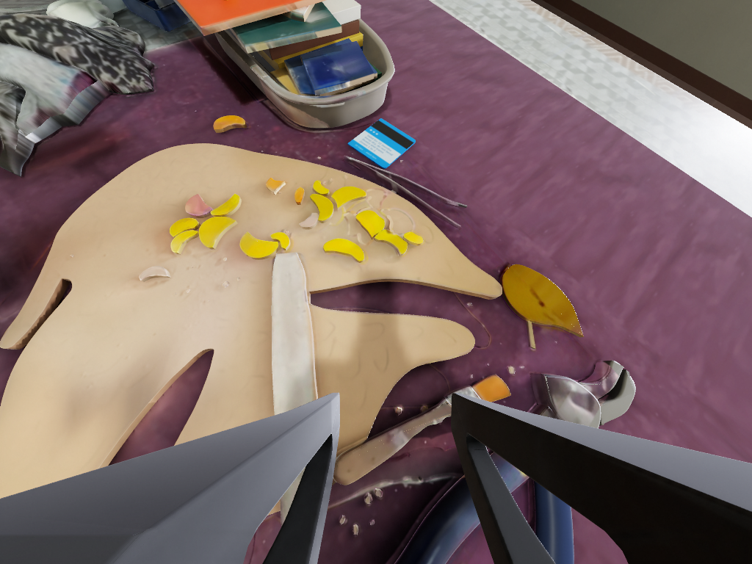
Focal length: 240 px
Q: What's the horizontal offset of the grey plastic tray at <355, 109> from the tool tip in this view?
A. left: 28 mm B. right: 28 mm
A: A
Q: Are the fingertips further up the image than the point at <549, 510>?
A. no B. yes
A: B
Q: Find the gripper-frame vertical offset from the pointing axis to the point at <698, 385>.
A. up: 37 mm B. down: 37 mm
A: B
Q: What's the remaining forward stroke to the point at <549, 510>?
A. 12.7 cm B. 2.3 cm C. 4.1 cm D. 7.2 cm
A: C
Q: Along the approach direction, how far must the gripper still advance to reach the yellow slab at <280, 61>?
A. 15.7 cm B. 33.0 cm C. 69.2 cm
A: A
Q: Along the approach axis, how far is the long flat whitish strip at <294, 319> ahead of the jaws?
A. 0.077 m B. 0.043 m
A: A
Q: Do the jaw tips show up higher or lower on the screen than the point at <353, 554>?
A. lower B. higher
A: B
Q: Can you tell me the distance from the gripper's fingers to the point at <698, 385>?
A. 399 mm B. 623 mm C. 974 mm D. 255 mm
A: D
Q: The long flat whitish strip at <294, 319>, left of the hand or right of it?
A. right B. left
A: B
